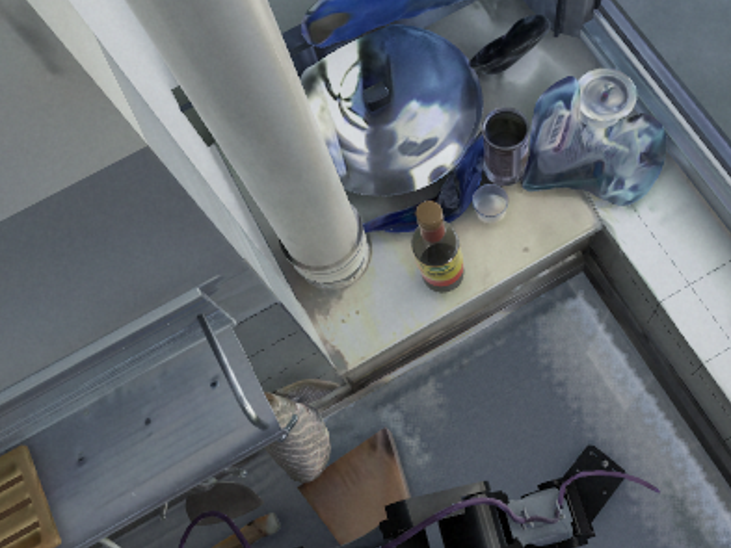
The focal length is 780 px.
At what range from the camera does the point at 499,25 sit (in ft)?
4.040

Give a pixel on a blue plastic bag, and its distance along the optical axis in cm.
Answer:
(382, 2), 111.4 cm

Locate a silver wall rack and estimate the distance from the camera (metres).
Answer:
[203,407], 0.745 metres

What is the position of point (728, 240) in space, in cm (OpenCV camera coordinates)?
(50.9, -4.7, 105.5)

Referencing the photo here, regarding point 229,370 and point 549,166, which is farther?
point 549,166

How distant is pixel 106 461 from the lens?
74.3 centimetres

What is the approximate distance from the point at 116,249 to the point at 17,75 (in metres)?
0.192

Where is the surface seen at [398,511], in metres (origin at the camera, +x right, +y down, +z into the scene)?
(0.033, 0.227, 0.747)

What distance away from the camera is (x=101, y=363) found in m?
0.709

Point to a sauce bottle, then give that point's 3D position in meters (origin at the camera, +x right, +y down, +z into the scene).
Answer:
(443, 249), at (0.096, -0.030, 0.951)

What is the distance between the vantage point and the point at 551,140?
3.559 ft

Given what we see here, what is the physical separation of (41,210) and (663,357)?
37.10 inches

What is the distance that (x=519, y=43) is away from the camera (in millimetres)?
1115

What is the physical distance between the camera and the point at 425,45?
1171 mm

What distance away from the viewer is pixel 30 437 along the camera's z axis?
76.3 cm

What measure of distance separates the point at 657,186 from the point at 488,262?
272 millimetres

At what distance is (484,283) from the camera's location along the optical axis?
109.3 cm

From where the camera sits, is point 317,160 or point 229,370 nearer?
point 229,370

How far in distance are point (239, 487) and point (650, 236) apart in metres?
0.670

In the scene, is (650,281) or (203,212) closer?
(203,212)
